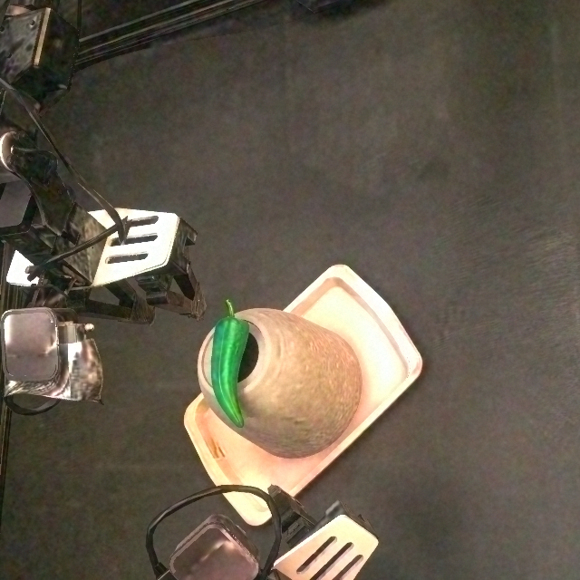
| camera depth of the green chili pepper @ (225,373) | 1.13 m |
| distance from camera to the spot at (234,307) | 1.33 m |
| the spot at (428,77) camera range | 1.30 m |
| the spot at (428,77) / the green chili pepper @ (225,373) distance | 0.36 m |
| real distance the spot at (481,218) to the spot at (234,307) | 0.26 m |
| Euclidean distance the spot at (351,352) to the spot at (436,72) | 0.28 m |
